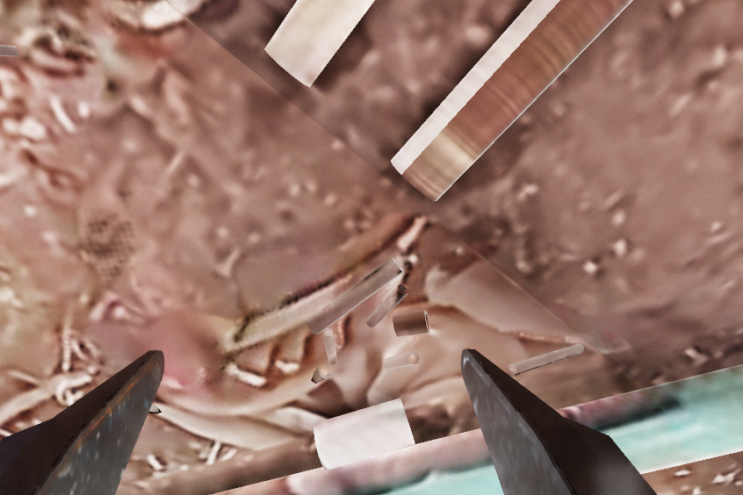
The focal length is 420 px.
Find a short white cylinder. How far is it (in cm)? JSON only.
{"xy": [378, 440], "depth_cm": 18.7}
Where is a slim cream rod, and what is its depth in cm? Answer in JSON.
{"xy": [312, 25], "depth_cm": 12.1}
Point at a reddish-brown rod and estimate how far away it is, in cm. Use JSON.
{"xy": [524, 57], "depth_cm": 12.3}
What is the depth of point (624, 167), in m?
0.160
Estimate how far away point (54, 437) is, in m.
0.066
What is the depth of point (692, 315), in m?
0.192
